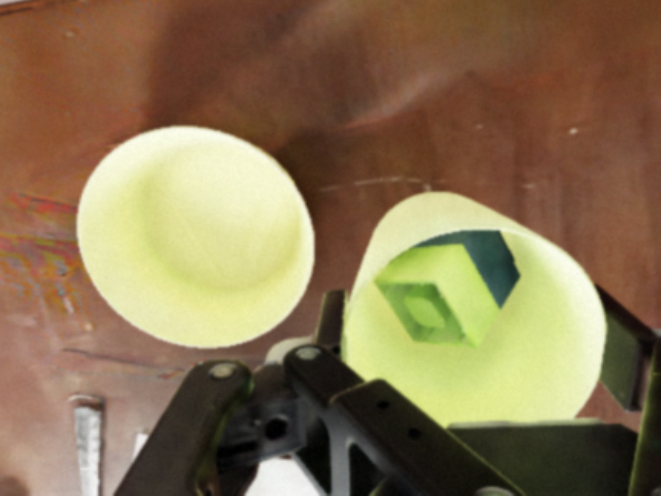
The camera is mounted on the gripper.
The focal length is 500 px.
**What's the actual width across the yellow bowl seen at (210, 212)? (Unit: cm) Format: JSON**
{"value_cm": 12.0}

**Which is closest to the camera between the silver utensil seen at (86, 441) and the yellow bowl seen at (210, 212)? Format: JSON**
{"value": "yellow bowl"}

